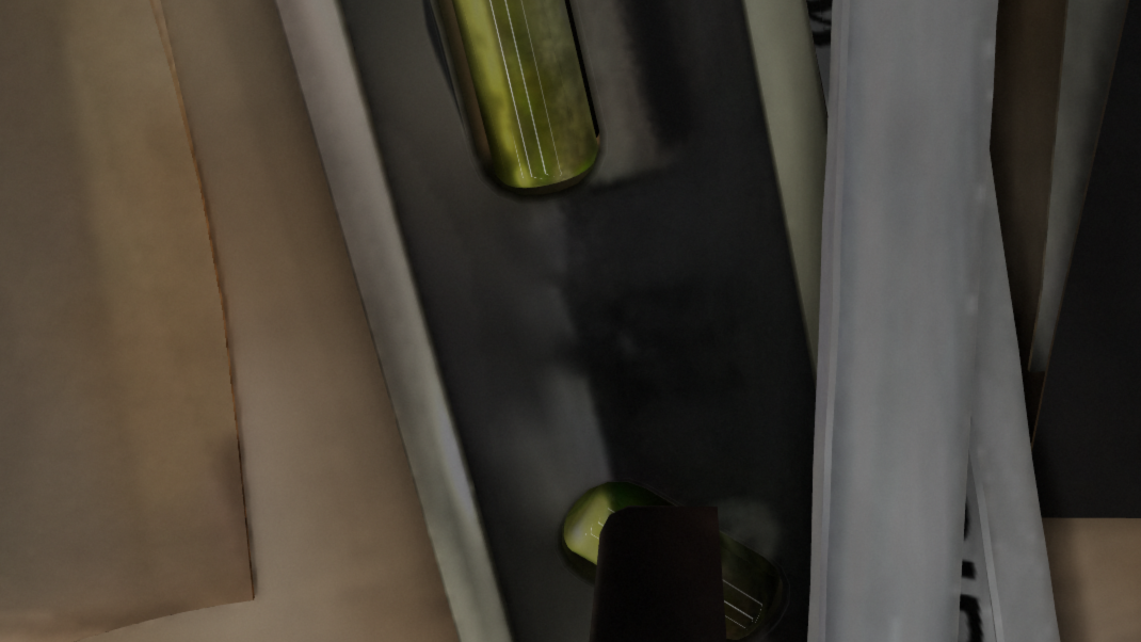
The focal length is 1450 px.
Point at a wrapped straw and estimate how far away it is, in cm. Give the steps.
Location: (882, 419)
Edge pixels: (822, 233), (982, 242)
Span in pixels = √((982 - 822)² + (242 - 233)²) = 160 px
Physical span ≈ 1.3 cm
Distance = focal length × physical span / span in pixels = 1450 × 1.3 / 160 = 11.8 cm
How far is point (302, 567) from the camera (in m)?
0.15
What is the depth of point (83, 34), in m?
0.13
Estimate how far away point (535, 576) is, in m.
0.14
